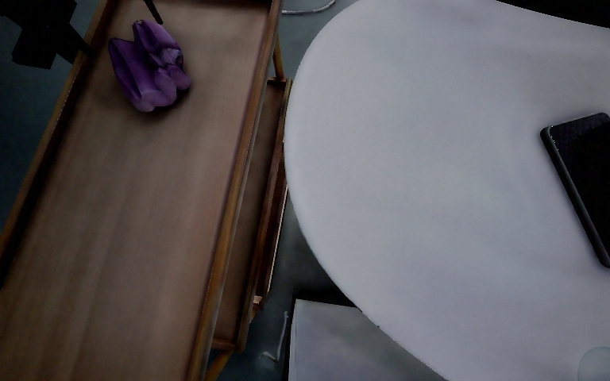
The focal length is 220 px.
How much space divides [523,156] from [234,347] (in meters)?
0.572

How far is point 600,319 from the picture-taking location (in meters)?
0.221

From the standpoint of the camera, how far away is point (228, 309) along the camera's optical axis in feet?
1.614

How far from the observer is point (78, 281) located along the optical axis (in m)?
0.290

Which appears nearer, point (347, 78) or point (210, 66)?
point (347, 78)

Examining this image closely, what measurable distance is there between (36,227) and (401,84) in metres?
0.514

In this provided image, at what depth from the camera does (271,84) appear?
0.592m

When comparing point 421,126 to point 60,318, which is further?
point 60,318

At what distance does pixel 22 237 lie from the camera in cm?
30.1

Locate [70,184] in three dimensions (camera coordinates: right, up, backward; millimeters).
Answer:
(-336, 9, -316)

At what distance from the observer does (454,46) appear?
0.271m

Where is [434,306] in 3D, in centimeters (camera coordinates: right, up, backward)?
(12.7, -11.4, -21.7)

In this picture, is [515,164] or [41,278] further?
[41,278]

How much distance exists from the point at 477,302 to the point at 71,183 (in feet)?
1.733

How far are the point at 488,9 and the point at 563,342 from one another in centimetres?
38.6

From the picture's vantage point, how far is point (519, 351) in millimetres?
213

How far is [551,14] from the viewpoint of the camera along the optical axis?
0.433 meters
